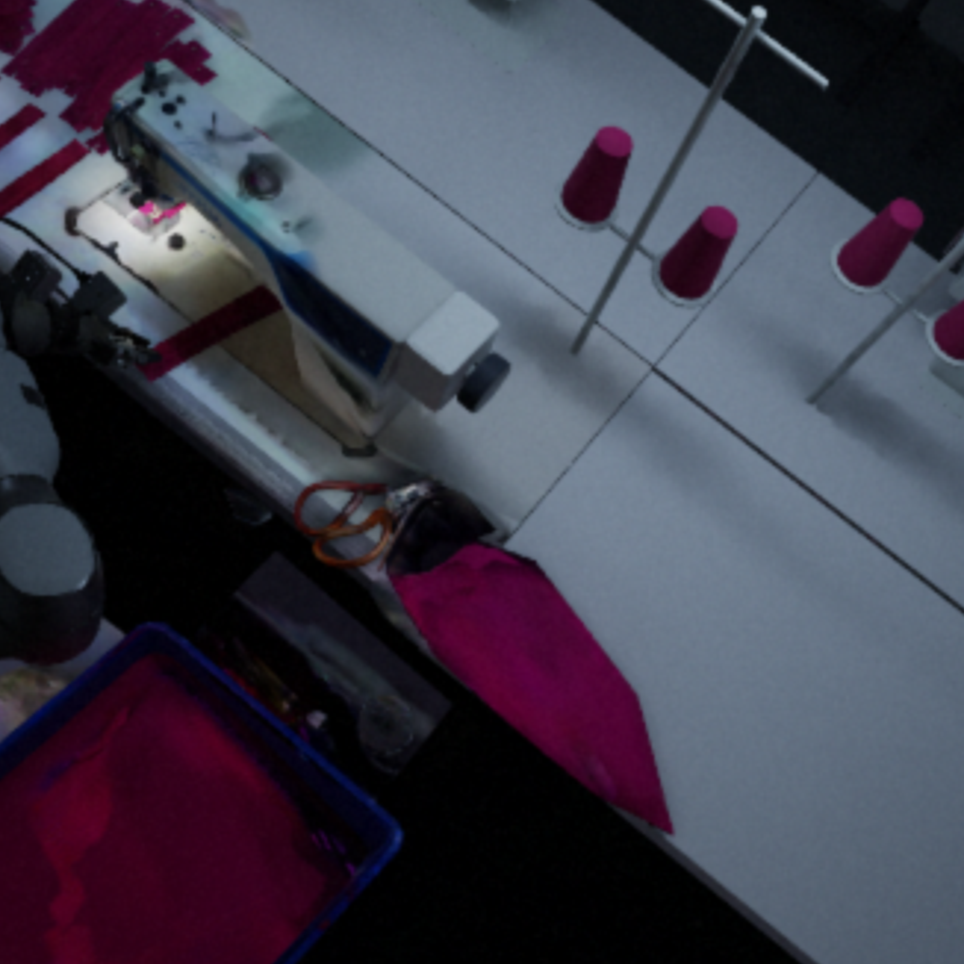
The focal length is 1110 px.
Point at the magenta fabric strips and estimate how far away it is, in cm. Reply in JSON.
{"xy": [7, 196], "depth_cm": 145.6}
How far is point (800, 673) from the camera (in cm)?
145.8
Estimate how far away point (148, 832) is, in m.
1.367
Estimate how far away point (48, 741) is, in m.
1.410
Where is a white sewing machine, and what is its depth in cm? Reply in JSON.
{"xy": [396, 316], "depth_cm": 125.5}
